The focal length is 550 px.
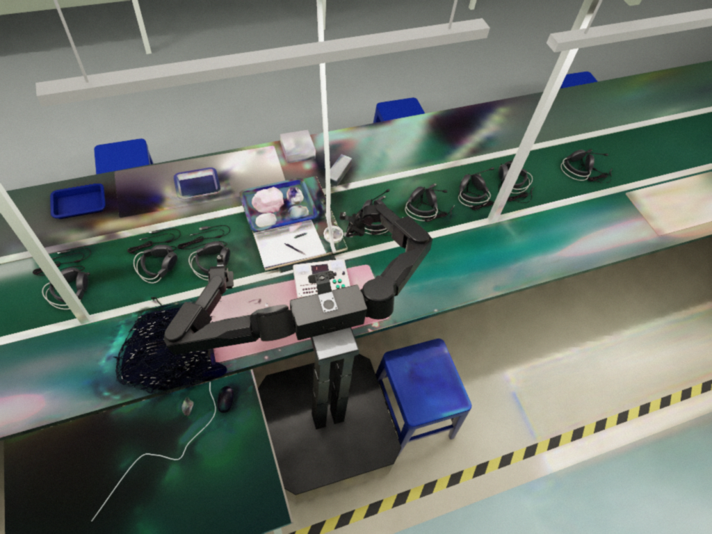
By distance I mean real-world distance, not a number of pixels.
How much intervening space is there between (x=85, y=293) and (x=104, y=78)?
1383 mm

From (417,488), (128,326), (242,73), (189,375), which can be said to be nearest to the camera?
(242,73)

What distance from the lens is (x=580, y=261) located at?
2.797 m

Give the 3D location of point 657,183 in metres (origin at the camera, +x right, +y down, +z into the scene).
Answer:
(1.728, -0.480, 3.152)

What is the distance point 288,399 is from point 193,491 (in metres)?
0.789

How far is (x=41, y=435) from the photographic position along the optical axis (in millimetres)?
2105

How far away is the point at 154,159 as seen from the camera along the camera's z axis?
3.896 meters

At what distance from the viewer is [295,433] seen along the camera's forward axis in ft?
8.764

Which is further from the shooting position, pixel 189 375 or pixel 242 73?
pixel 189 375

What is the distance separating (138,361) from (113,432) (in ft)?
0.935

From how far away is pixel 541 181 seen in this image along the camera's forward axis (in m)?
3.091

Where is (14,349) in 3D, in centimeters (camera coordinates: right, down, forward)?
(-143.1, 34.5, 230.2)

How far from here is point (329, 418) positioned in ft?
8.944

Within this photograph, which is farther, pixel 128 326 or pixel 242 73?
pixel 128 326

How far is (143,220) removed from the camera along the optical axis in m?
2.722

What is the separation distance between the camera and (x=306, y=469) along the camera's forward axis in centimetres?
258.2

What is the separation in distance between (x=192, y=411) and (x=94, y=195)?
4.228 ft
